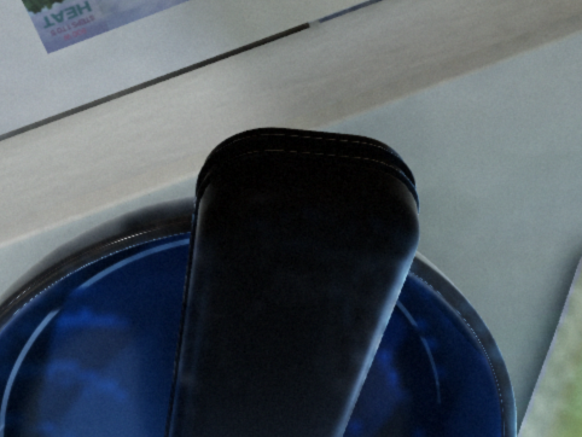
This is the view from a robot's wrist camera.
The camera sees pixel (x=23, y=50) at a depth of 17.7 inches.
Pixel (x=173, y=319) is at a depth of 12.6 inches.
The distance between the lens and the black elongated case at (x=261, y=433) is 10.5 inches.
Relative to the camera, pixel (x=73, y=383) sits at a depth of 12.6 inches.
A string stretched from pixel (x=173, y=319) to the black elongated case at (x=261, y=433) would measure 2.7 inches.
The distance from pixel (x=73, y=383) to pixel (x=73, y=149) is 5.4 inches.
